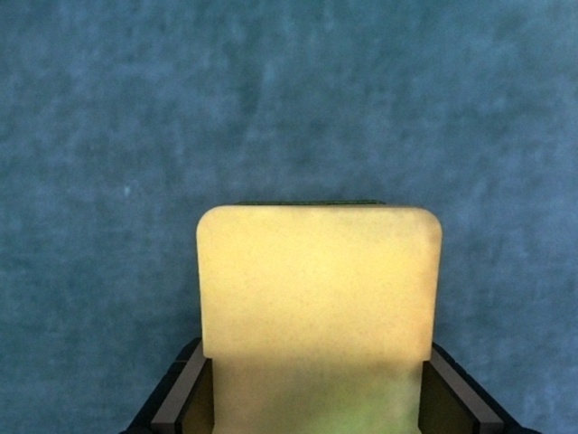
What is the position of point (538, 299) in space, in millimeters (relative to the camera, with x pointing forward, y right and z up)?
(86, 108, -36)

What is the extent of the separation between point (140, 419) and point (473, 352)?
125 millimetres

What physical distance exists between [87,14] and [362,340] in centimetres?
15.8

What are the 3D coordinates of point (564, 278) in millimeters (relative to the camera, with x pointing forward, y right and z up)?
(85, 118, -26)

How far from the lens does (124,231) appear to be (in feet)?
0.287

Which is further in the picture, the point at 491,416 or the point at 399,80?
the point at 399,80

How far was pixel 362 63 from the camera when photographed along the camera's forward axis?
0.261 feet

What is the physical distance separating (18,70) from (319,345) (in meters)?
0.159

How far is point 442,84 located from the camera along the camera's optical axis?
0.079 metres

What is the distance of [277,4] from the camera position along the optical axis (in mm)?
78

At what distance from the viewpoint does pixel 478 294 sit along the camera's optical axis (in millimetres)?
86

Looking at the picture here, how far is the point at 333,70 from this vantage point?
0.262 feet

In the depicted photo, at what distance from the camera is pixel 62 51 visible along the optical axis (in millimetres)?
82

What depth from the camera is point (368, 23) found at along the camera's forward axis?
0.078m

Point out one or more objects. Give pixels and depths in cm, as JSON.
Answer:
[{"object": "yellow sponge", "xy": [269, 281], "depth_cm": 5.6}]

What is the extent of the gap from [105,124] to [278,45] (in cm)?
7.9

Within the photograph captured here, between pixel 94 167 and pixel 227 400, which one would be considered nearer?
pixel 227 400
